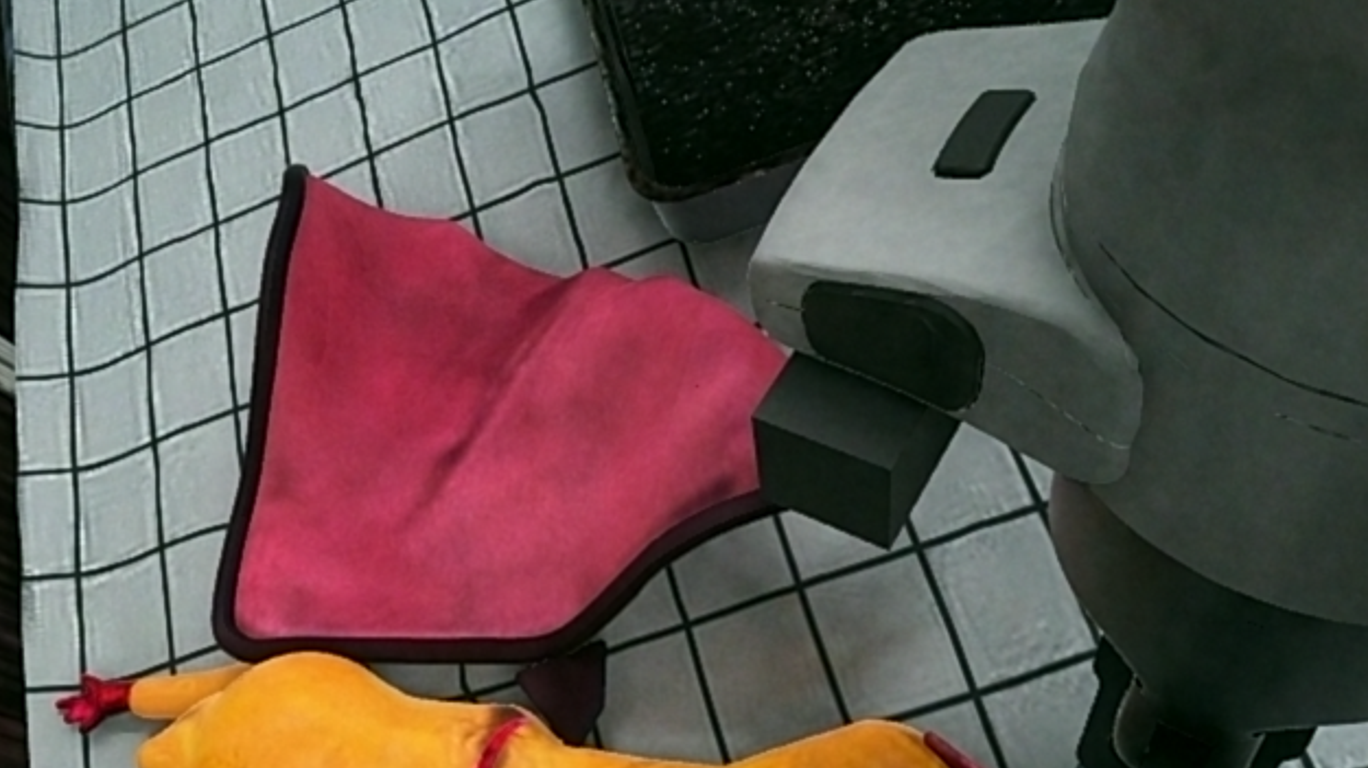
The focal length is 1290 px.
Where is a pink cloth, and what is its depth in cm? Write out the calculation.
Position in the image: (427, 405)
Edge pixels: (452, 664), (553, 276)
Apparent size = √((553 - 452)² + (664 - 276)²) = 401 px
True size ≈ 14.1 cm
Distance from the camera = focal length · true size / apparent size = 1290 · 14.1 / 401 = 45.4 cm
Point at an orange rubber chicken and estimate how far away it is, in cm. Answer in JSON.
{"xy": [309, 736], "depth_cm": 38.1}
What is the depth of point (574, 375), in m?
0.418
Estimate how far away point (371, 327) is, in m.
0.491
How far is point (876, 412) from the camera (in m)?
0.211
